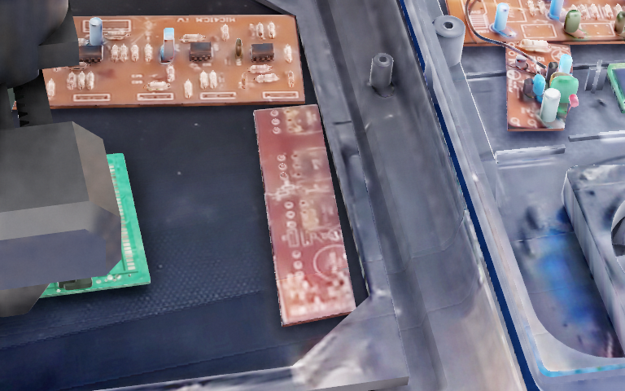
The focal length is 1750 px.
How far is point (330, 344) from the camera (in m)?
0.61
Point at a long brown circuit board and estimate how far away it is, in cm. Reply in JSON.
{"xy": [134, 63], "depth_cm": 70.5}
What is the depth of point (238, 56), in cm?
71.2
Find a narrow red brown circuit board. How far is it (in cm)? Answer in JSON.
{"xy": [303, 267], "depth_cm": 63.5}
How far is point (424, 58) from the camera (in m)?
0.71
